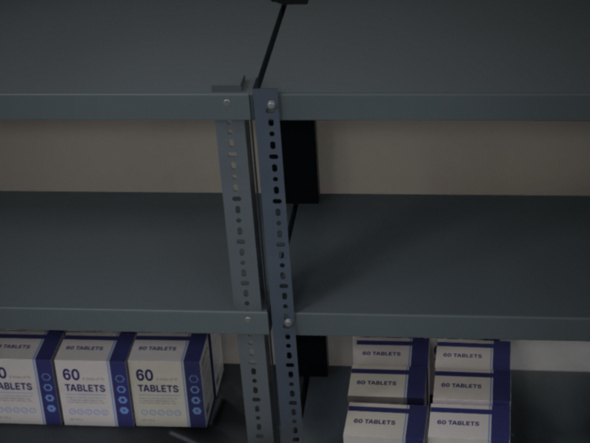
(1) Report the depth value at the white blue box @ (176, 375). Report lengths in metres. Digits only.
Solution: 2.62
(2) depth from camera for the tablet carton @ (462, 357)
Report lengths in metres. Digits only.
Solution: 2.60
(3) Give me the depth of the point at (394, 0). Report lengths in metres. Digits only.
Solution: 2.40
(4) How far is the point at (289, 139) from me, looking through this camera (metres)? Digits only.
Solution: 2.54
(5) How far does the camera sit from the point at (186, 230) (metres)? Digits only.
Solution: 2.54
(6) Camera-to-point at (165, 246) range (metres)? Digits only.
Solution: 2.49
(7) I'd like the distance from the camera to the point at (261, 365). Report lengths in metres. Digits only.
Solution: 2.35
